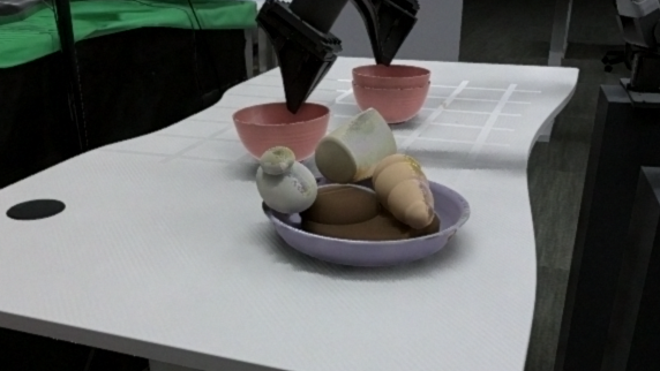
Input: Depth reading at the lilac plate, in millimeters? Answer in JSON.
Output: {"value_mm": 591}
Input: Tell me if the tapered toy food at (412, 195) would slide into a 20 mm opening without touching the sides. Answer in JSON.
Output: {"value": false}
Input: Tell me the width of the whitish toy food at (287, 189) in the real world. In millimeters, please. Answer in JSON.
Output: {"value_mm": 61}
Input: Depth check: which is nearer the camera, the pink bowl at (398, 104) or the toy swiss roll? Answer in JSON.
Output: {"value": "toy swiss roll"}
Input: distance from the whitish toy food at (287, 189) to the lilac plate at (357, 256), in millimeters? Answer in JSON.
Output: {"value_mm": 88}
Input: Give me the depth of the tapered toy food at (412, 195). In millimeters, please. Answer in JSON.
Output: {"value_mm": 612}
